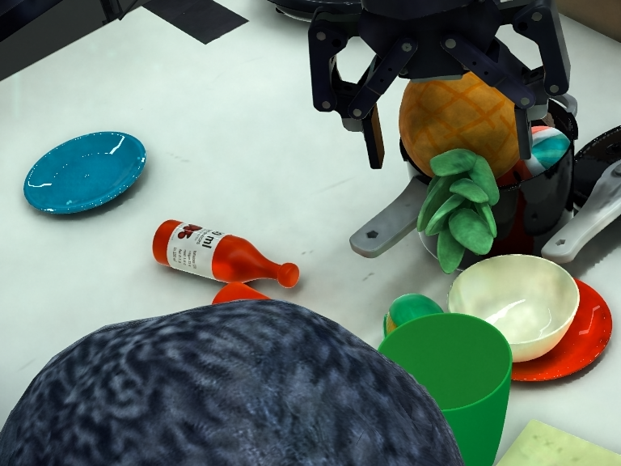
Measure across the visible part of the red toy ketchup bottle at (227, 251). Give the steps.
Real size ≈ 3.2 cm
Opposite edges: (220, 280), (232, 235)
Apparent size = sqrt((232 - 220)^2 + (280 - 235)^2) = 47 px
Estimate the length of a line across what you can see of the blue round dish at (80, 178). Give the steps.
Real size ≈ 9.9 cm
Opposite edges: (24, 192), (146, 152)
Apparent size = sqrt((146 - 24)^2 + (192 - 152)^2) = 128 px
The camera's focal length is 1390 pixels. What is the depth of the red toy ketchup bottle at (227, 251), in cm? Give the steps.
Depth = focal length * real size / apparent size = 1390 * 3.2 / 47 = 94.6 cm
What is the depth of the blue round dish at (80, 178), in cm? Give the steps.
Depth = focal length * real size / apparent size = 1390 * 9.9 / 128 = 107.5 cm
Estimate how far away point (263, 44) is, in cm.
121.3
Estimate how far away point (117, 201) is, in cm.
107.0
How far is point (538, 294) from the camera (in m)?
0.901
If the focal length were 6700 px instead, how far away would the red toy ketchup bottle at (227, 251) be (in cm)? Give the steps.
Depth = focal length * real size / apparent size = 6700 * 3.2 / 47 = 456.2 cm
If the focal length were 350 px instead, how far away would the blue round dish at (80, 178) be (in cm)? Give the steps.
Depth = focal length * real size / apparent size = 350 * 9.9 / 128 = 27.1 cm
